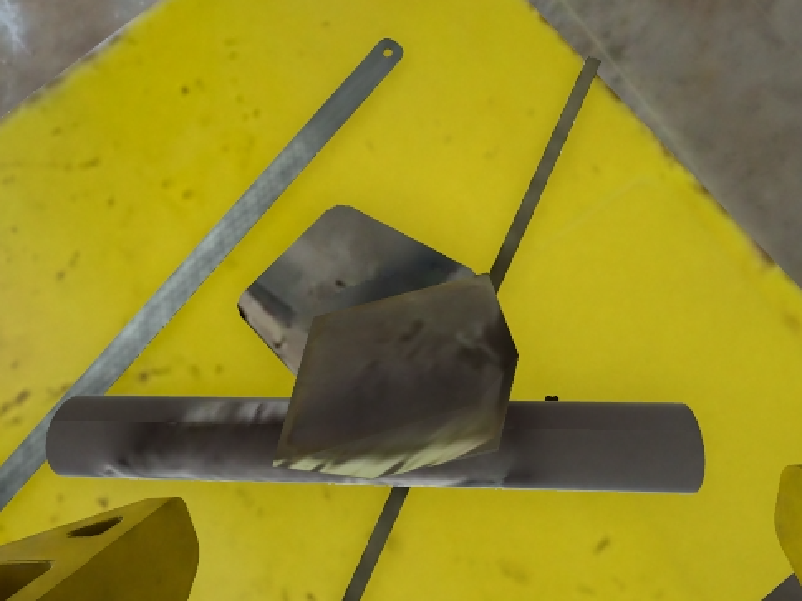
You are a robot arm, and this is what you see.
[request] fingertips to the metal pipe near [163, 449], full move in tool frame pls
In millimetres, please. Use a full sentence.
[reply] Using the gripper's own axes, the move from the fingertips to the metal pipe near [163, 449] is 100 millimetres to the left, 59 millimetres down and 81 millimetres forward.
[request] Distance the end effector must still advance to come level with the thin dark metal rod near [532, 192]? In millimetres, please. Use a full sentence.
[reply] Depth-wise, along the approach, the thin dark metal rod near [532, 192] lies in front of the fingers by 153 millimetres.
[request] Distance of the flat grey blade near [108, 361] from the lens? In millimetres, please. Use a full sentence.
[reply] The estimated depth of the flat grey blade from the camera is 227 millimetres.
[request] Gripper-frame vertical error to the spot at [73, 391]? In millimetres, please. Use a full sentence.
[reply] In the end effector's frame, the vertical correction needed to align with the spot at [73, 391] is 61 millimetres down.
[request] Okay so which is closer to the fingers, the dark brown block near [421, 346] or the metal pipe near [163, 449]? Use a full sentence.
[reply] Between the dark brown block near [421, 346] and the metal pipe, the end effector is closest to the dark brown block.
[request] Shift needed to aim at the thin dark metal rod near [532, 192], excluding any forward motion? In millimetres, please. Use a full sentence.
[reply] The sideways and vertical offset from the gripper's axis to the thin dark metal rod near [532, 192] is 33 millimetres to the right and 15 millimetres up.
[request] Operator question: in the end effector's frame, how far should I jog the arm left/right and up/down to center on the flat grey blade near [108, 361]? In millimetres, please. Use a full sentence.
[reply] The alignment correction needed for the flat grey blade near [108, 361] in the gripper's frame is 140 millimetres to the left and 50 millimetres down.
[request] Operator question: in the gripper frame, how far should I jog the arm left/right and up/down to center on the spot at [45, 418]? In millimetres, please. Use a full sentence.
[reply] Aligning the claw with the spot at [45, 418] in the gripper's own frame takes 164 millimetres to the left and 70 millimetres down.
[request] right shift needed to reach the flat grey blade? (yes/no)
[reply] no
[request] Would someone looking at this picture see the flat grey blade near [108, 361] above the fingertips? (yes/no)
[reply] Yes.
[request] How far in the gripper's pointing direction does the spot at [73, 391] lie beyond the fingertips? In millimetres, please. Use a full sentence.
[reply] The approach depth from the fingertips to the spot at [73, 391] is about 115 millimetres.
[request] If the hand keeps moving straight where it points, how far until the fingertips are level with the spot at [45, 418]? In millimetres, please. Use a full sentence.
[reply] The forward offset of the spot at [45, 418] from the gripper's fingertips along the gripper's pointing direction is 110 millimetres.
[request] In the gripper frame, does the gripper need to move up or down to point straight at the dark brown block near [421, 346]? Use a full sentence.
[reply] For pointing at the dark brown block near [421, 346], the required vertical shift in the gripper's frame is down.
